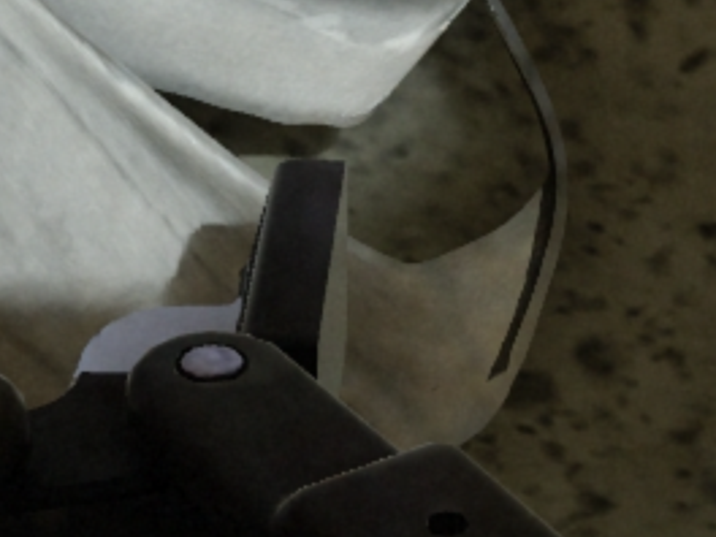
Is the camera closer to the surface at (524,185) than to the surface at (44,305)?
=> no
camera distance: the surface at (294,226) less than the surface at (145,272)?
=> yes
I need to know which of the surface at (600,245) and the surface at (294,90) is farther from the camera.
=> the surface at (600,245)
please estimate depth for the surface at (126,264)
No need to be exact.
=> 20cm
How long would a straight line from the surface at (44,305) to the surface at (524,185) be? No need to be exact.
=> 8cm
